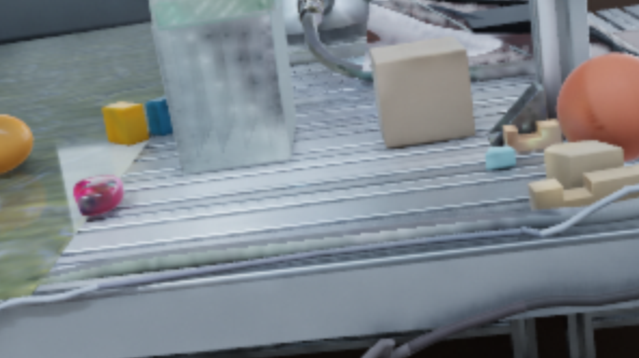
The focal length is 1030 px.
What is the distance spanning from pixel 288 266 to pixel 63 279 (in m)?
0.123

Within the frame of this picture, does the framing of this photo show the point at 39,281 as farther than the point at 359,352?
No

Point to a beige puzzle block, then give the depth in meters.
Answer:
(594, 156), 0.543 meters

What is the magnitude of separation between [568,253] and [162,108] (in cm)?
42.2

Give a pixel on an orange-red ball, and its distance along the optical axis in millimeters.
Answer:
(599,98), 570 millimeters

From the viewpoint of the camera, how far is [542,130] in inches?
25.55

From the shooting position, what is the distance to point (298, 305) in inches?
20.52

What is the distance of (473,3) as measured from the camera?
1201 mm

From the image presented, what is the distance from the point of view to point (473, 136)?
0.708 metres

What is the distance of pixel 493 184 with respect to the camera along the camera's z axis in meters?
0.601

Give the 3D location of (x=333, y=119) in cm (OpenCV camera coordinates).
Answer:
(1.1, -4.7, 81.7)

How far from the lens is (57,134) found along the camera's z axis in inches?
36.11

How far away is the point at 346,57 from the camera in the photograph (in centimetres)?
107.9

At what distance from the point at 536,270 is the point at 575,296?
0.071 feet

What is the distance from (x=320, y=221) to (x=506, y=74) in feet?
1.107

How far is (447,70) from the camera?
69.3 cm

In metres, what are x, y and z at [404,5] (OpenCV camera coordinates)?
(0.092, -0.190, 1.137)
